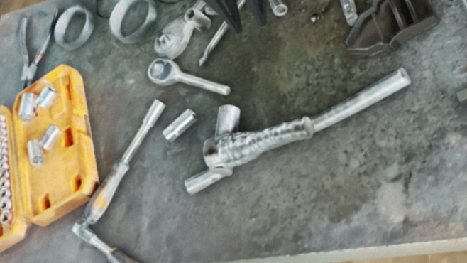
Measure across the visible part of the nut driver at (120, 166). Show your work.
Physical size ~ 19.9 cm
Edge pixels: (87, 222), (159, 101)
Size in pixels = sqrt((159 - 87)**2 + (222 - 101)**2) = 141 px
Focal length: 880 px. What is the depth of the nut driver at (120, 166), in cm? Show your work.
Distance from the camera = focal length * physical size / size in pixels = 880 * 19.9 / 141 = 124.2 cm
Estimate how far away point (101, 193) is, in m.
1.241
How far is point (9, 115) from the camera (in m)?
1.419
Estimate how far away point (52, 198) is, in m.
1.311
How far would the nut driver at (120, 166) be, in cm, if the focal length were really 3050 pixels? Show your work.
Distance from the camera = focal length * physical size / size in pixels = 3050 * 19.9 / 141 = 430.5 cm
